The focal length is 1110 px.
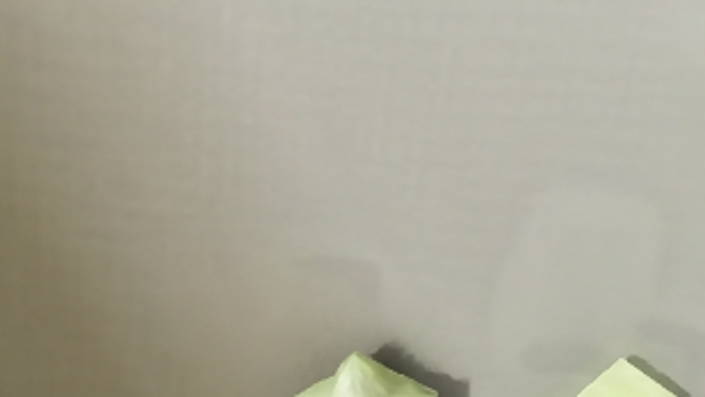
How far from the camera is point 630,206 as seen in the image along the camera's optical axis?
0.115 meters

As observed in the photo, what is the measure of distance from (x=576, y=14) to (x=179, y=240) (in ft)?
0.159

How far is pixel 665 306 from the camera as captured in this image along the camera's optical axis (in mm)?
120

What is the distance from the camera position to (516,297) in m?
0.122

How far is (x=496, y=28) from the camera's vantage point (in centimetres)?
10.8

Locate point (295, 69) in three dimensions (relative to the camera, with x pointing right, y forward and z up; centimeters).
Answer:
(-0.6, 11.2, 1.3)

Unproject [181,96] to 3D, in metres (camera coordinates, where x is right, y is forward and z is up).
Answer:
(-0.017, 0.115, 0.010)

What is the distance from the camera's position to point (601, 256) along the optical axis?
11.8 cm

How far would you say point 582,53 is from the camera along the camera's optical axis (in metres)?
0.108

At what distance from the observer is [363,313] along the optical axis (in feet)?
0.408

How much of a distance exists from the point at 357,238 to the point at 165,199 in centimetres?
2.1

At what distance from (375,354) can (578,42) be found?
0.140 feet

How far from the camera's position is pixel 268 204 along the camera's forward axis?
0.391 ft

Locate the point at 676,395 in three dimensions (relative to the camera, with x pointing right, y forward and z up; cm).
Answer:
(3.8, 12.6, -2.3)

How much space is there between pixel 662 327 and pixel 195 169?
2.13 inches

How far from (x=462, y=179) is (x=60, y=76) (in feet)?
0.137

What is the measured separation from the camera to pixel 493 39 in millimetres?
109
